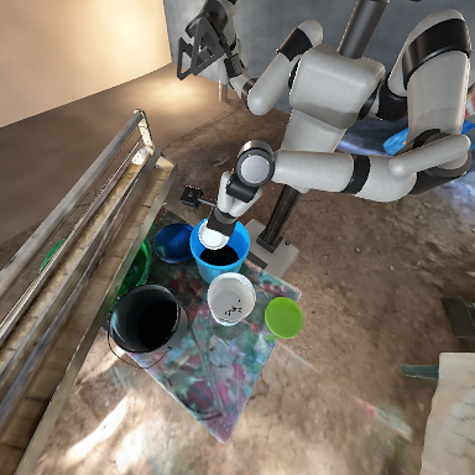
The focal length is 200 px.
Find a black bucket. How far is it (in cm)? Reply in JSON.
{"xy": [158, 328], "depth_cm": 64.4}
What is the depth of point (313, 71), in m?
0.486
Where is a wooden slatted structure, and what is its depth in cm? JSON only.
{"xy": [41, 377], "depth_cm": 47.6}
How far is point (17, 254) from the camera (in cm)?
39.2
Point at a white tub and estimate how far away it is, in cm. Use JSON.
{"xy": [240, 288], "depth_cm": 66.4}
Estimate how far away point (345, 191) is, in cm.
32.2
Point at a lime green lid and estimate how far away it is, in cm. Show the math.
Position in the image: (291, 324)
Opposite edges: (270, 330), (296, 304)
Apparent span = √((296 - 270)² + (330 - 304)²) = 37 px
Real span ≈ 13.2 cm
Distance from the camera = focal length · real span / apparent span = 200 · 13.2 / 37 = 71.4 cm
